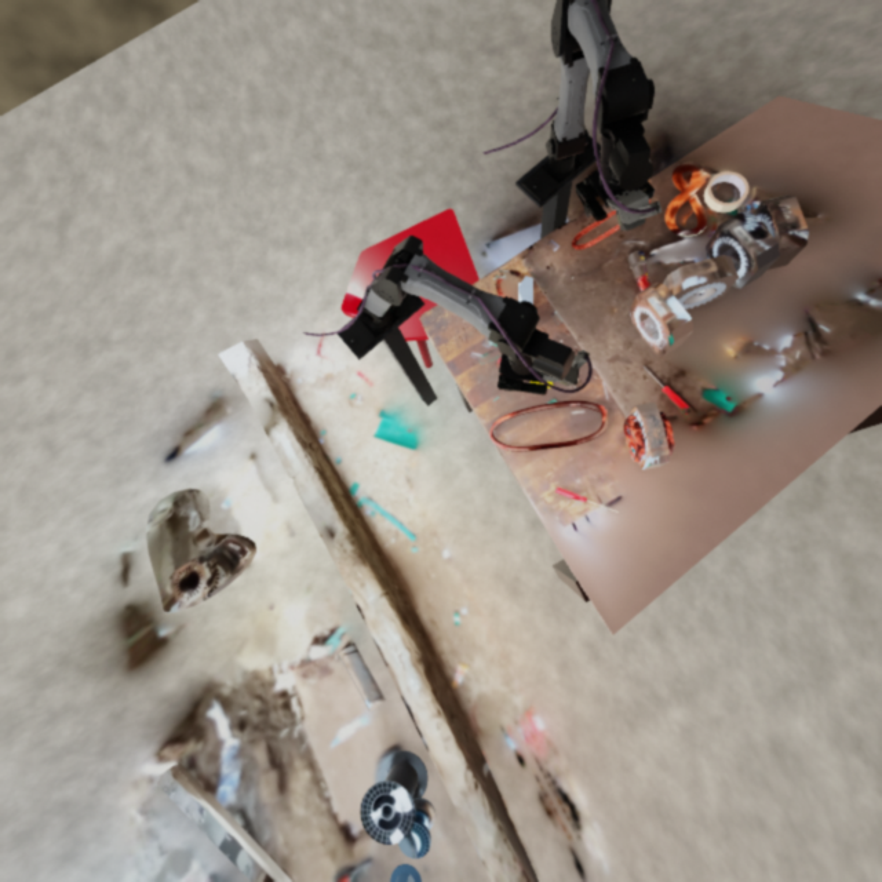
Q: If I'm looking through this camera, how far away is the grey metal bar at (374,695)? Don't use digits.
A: One hundred eighty-four centimetres
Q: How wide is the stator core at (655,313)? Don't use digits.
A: Sixteen centimetres
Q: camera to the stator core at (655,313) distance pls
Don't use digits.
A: One hundred eleven centimetres
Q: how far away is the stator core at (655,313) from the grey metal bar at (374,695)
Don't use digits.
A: One hundred fifty-seven centimetres
